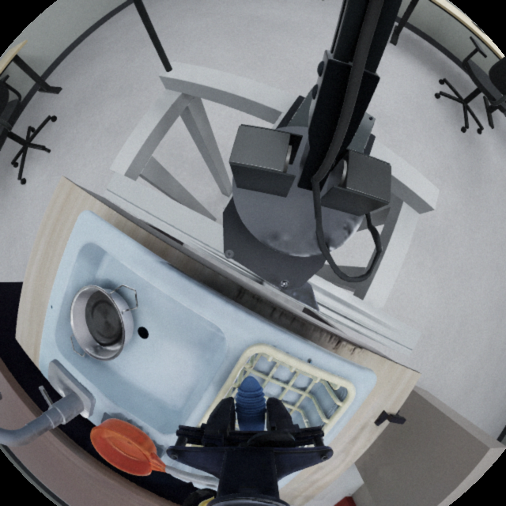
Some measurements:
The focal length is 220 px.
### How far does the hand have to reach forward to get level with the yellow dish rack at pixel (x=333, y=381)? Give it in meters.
About 0.027m along the axis.

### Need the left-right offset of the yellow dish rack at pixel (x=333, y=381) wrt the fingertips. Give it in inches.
Roughly 3.2in right for the yellow dish rack at pixel (x=333, y=381).

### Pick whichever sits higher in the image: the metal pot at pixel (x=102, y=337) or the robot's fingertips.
The metal pot at pixel (x=102, y=337) is higher in the image.

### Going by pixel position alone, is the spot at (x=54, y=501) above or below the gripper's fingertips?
The spot at (x=54, y=501) appears below the gripper's fingertips in the camera image.

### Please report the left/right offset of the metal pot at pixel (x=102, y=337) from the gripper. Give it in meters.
About 0.205m left.

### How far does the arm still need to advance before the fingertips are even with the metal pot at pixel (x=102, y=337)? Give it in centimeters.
It's 8.2cm.

